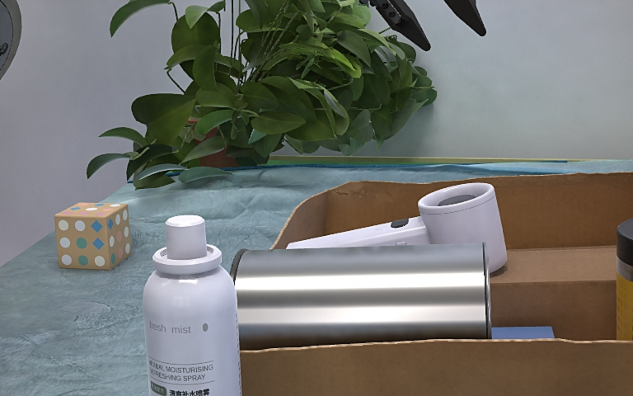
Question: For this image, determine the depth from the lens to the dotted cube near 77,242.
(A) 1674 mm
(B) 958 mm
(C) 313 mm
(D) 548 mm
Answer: (B)

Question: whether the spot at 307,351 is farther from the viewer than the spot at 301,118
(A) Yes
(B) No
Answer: (B)

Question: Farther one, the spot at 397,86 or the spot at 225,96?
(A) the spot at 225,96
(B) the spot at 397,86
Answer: (B)

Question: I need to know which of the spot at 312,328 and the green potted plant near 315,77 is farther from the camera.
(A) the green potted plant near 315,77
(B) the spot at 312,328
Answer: (A)

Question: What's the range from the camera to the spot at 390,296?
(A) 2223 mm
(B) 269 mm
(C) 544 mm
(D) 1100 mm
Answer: (C)

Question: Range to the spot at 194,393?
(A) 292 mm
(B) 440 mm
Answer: (B)

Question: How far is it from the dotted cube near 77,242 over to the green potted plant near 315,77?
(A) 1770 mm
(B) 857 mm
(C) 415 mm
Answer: (C)

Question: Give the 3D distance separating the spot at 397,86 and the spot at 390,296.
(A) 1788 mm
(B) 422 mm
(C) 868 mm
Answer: (C)

